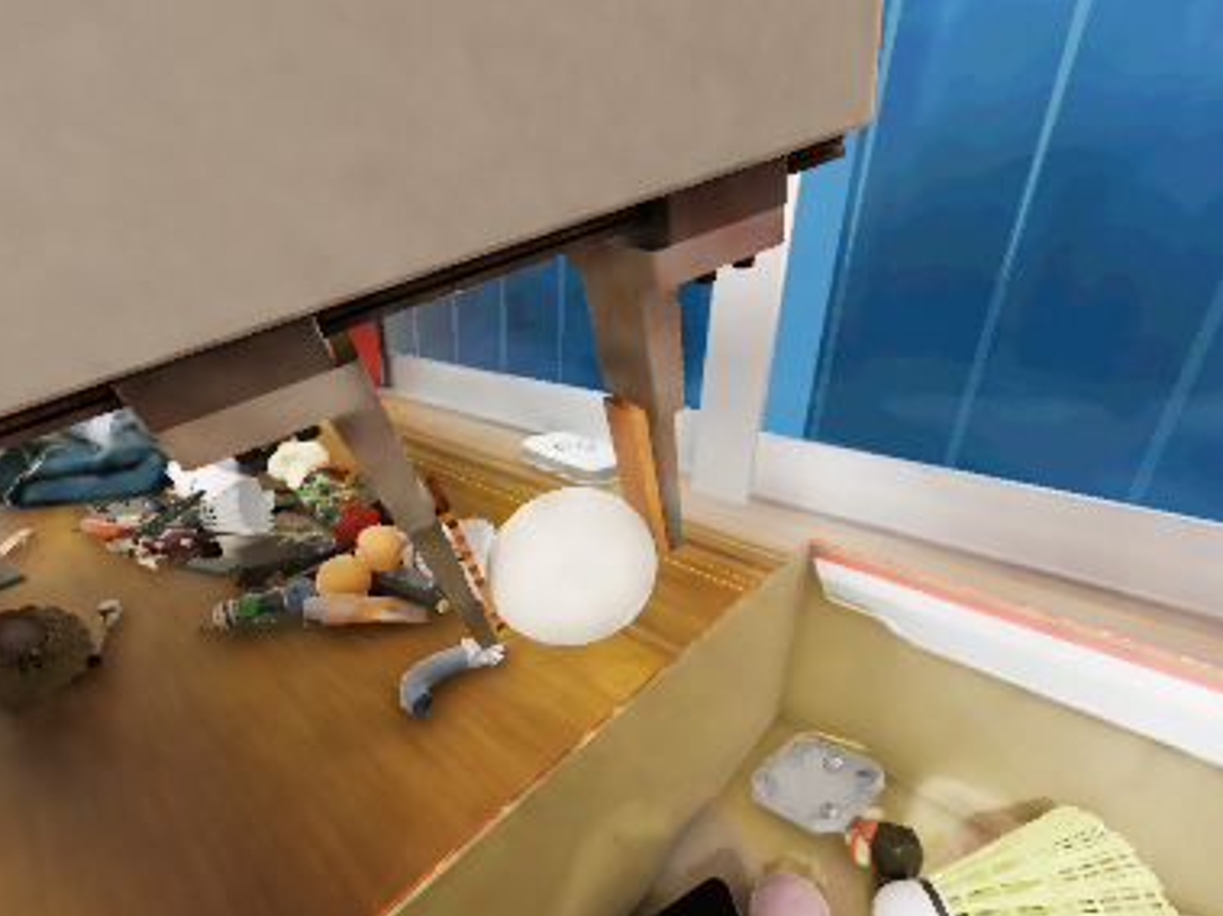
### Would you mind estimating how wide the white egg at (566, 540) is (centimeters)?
approximately 3.8 cm

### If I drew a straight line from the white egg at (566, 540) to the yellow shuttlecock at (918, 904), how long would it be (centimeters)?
approximately 20.5 cm

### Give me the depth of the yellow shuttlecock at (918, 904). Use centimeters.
approximately 20.1 cm

